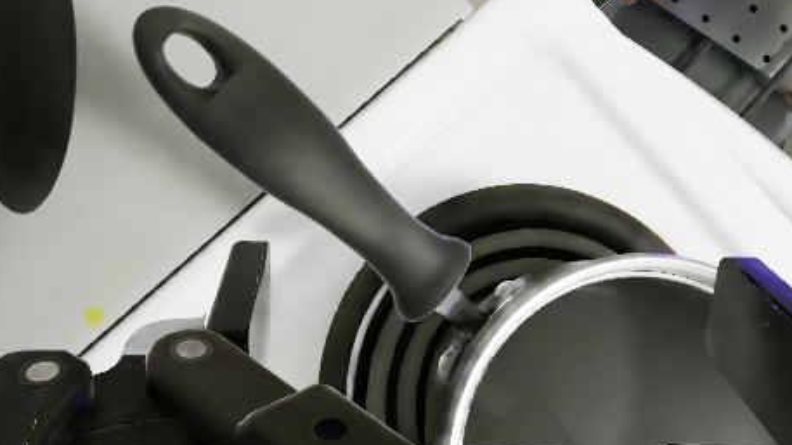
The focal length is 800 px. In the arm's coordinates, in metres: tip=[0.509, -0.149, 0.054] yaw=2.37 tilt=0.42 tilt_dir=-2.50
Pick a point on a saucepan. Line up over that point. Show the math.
Saucepan: pixel (250, 85)
Going straight down, the gripper lands at: (404, 251)
Offset right in the image ≈ -0.054 m
Offset up in the image ≈ 0.050 m
Image right, in the arm's axes = (cos(yaw), sin(yaw)) = (cos(2.37), sin(2.37)) = (-0.717, 0.697)
Image up, in the arm's axes = (-sin(yaw), cos(yaw)) = (-0.697, -0.717)
Move = offset right × image right + offset up × image up = -0.054 × (-0.717, 0.697) + 0.050 × (-0.697, -0.717) = (0.004, -0.073) m
New position = tip + move = (0.509, -0.149) + (0.004, -0.073) = (0.513, -0.222) m
Length of the move = √(0.004² + (-0.073)²) = 0.073 m
Lined up already (within 0.02 m)? 0.073 ≥ 0.02, so no
